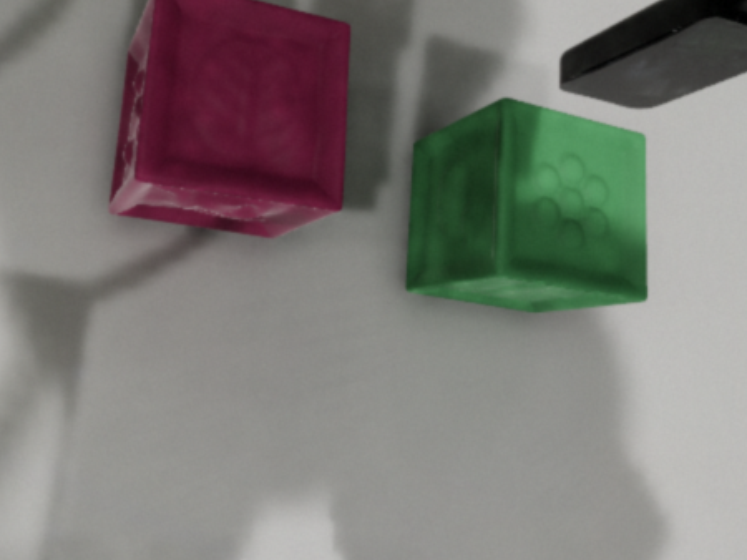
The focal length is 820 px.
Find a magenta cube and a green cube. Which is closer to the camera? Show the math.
Magenta cube: at (203, 103), depth ≈ 20.6 cm
Green cube: at (541, 248), depth ≈ 23.7 cm
Depths: 20.6 < 23.7
Closer: magenta cube
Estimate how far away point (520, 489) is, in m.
0.279
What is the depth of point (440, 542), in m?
0.264
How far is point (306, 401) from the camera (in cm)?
25.5
